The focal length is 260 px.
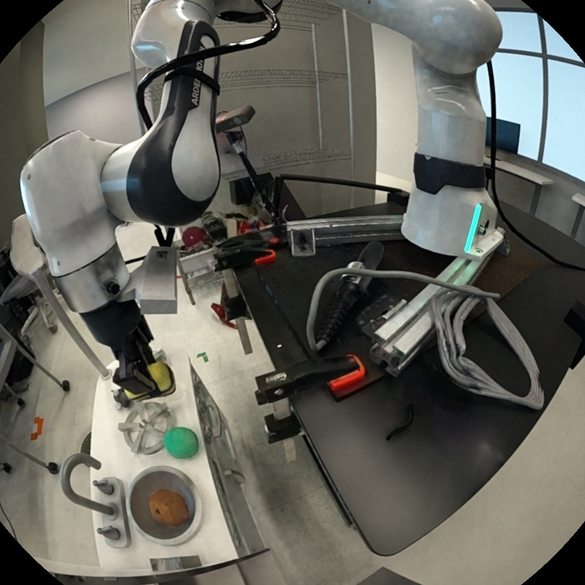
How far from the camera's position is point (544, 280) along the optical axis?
1.090ft

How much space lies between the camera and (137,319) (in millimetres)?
267

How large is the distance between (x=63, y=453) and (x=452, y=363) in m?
1.502

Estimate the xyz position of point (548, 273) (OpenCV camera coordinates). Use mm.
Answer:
(542, -41, 347)

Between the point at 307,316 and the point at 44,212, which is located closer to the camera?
the point at 44,212

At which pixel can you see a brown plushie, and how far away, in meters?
(170, 508), 0.300 meters

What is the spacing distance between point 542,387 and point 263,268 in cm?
44.6

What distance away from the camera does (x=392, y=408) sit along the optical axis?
218 millimetres

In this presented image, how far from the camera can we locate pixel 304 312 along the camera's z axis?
32.5 centimetres

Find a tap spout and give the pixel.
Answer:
(68, 462)

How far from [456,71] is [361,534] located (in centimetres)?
52.6

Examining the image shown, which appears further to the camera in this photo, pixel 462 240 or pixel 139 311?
pixel 462 240

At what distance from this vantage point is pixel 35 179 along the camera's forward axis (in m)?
0.124

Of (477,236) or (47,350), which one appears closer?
(477,236)

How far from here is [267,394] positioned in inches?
8.19

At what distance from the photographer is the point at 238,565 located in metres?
0.418

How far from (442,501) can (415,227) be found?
0.366 meters

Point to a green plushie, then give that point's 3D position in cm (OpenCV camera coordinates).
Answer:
(178, 437), at (-21.0, 26.9, 38.9)

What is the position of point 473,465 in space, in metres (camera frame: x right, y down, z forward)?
(0.164, 0.156, 0.152)

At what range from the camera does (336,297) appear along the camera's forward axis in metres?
0.307
